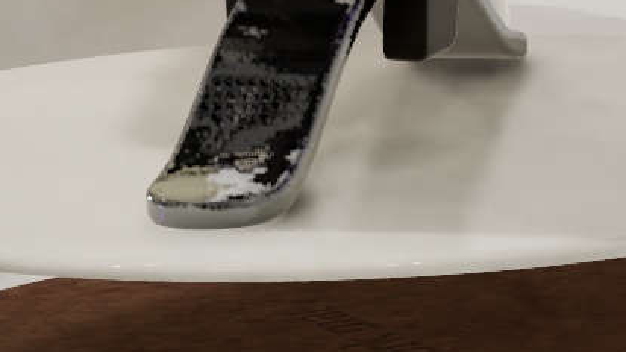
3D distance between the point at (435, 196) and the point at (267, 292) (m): 0.117
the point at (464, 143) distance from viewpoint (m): 0.738
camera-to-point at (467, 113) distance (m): 0.766
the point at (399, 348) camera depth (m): 0.756
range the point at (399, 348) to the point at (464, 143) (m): 0.040
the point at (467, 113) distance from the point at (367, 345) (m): 0.044
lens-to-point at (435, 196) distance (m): 0.697
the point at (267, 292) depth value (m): 0.809
